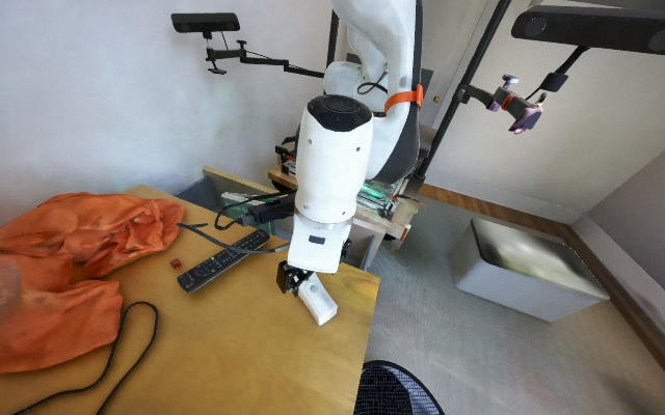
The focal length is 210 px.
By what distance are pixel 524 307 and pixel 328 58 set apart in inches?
73.78

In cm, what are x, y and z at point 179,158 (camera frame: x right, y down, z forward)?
(-61.9, -19.9, 82.8)

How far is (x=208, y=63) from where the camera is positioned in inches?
31.94

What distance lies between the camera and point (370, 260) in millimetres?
832

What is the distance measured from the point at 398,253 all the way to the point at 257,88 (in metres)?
1.449

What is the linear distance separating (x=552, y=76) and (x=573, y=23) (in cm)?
6.0

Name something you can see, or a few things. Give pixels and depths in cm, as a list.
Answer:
- orange cloth (48, 252): 36.5 cm
- laundry hamper (435, 403): 62.8 cm

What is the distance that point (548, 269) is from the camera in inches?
47.28

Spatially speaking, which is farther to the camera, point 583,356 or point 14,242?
point 583,356

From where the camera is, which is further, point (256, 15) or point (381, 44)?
point (256, 15)

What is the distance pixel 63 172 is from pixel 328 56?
3.259 feet

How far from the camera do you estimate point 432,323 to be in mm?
1224

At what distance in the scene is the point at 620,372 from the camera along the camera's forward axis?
3.819 feet

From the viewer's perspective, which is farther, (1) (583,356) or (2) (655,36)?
(1) (583,356)

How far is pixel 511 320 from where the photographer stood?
131.3cm

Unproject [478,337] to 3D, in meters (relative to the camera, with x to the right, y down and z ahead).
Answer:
(0.853, 0.762, 1.198)

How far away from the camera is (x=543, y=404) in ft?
3.285

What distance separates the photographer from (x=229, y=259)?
1.556 ft
